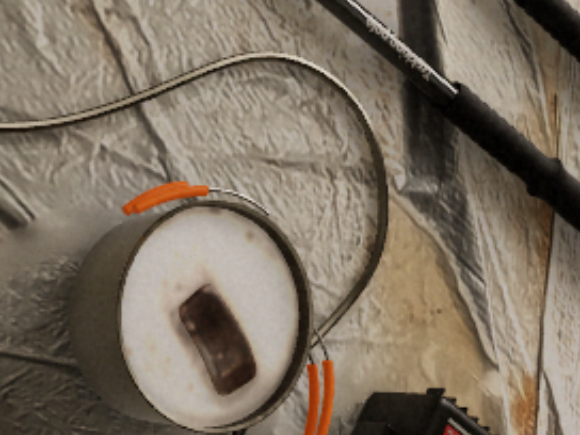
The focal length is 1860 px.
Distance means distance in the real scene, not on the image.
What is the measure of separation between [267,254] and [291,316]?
38 millimetres

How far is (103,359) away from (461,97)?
31.0 cm

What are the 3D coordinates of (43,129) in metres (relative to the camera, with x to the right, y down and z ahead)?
(-0.133, -0.048, 1.016)

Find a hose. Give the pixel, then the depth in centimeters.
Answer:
(382, 199), 114.8 centimeters

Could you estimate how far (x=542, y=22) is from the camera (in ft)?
4.007

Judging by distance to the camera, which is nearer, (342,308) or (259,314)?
(259,314)

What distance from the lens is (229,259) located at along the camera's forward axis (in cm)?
101.6

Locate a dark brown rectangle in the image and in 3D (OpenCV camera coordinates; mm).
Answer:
(203, 310), at (-46, 50, 1001)

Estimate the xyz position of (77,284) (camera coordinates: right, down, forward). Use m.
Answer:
(-0.115, 0.037, 1.014)

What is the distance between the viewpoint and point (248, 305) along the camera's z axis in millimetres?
1022

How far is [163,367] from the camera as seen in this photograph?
3.241 ft

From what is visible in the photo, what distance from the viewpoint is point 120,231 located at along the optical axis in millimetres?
1019

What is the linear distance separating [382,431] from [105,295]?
19.9 centimetres

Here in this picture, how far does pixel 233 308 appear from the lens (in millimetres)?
1016

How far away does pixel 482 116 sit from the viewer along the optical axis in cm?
117.3

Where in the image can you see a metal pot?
(203, 246)

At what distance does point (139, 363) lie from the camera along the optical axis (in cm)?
98.0
